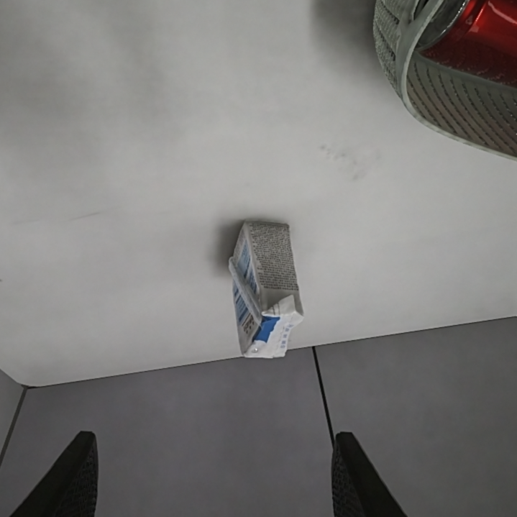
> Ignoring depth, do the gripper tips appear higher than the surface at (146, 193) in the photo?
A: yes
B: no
B
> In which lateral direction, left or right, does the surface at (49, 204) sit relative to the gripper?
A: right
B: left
B
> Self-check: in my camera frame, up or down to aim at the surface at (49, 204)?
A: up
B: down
A
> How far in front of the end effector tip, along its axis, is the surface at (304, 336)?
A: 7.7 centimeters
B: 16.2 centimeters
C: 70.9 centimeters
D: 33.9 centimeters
D
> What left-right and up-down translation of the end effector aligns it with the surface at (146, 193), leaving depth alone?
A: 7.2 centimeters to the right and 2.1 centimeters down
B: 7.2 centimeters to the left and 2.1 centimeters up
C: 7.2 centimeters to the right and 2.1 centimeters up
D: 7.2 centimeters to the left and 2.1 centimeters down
B
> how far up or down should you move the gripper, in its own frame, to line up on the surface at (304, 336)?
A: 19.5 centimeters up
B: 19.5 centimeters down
B
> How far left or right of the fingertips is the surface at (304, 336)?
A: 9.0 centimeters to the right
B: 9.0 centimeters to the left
A
